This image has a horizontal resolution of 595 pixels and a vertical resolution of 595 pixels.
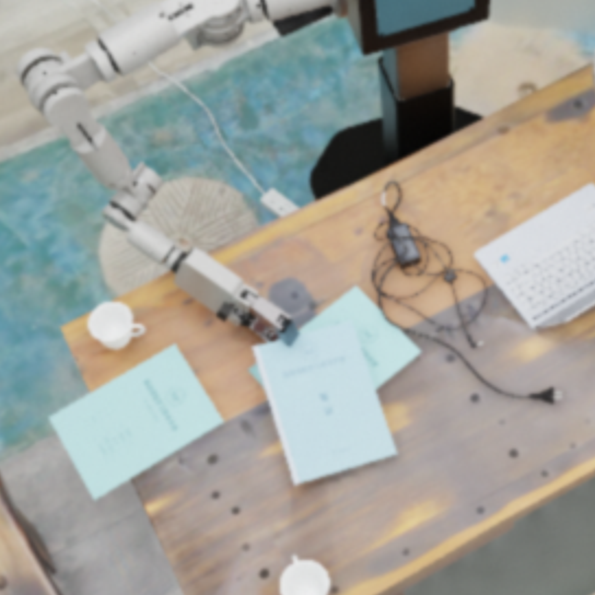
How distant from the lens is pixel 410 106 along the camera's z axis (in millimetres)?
3151

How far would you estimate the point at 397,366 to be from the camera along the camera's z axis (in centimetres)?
292.6

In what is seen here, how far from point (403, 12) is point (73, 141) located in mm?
708

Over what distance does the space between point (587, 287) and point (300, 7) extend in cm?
83.9

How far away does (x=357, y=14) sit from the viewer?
9.263 ft

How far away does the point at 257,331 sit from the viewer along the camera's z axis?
9.656 ft

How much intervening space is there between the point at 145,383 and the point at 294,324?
338 mm

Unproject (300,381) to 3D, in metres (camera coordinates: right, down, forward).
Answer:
(0.007, 0.167, 2.877)

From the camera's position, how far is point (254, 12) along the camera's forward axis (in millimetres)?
2761

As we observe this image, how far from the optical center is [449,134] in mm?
3299

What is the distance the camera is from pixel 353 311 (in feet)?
9.822

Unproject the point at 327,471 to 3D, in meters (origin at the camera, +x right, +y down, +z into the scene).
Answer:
(0.059, 0.336, 2.813)

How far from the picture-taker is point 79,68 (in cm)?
267.3
